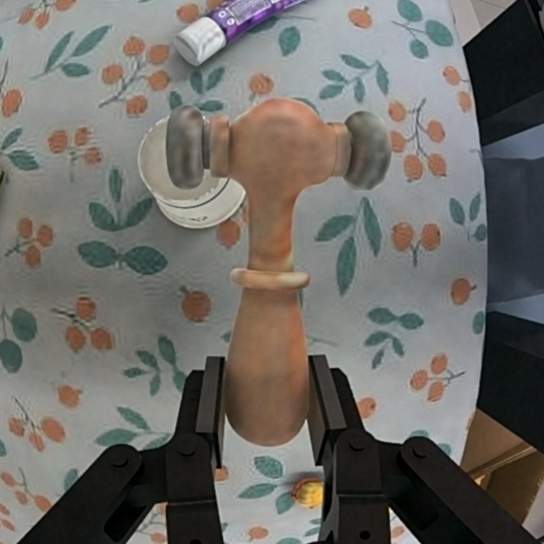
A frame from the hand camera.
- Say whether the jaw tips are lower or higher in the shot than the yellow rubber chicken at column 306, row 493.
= higher
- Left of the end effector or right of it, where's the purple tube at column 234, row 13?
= left
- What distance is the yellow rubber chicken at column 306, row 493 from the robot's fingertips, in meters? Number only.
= 0.22
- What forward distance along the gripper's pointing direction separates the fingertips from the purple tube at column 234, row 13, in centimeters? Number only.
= 20
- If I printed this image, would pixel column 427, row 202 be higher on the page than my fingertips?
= yes
